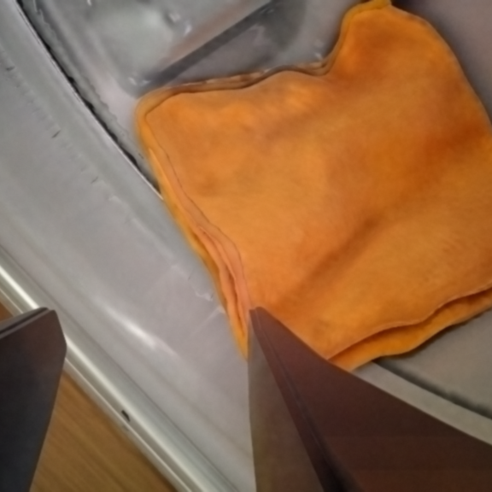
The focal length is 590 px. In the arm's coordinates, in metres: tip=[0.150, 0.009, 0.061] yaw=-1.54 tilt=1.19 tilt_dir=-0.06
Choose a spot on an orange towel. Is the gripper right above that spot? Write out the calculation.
Orange towel: pixel (348, 260)
Going straight down, the gripper lands at: (115, 406)
Offset right in the picture ≈ 0.055 m
Offset up in the picture ≈ 0.030 m
Picture right, in the arm's axes = (cos(yaw), sin(yaw)) = (cos(-1.54), sin(-1.54)) = (0.031, -1.000)
Picture up, in the arm's axes = (-sin(yaw), cos(yaw)) = (1.000, 0.031)
Move = offset right · picture right + offset up · picture up = 0.055 · (0.031, -1.000) + 0.030 · (1.000, 0.031) = (0.032, -0.054) m
Goal = tip + move = (0.150, 0.009) + (0.032, -0.054) = (0.182, -0.045) m
Length of the move = √(0.032² + (-0.054)²) = 0.063 m
Lined up (within 0.02 m)? 0.063 ≥ 0.02, so no
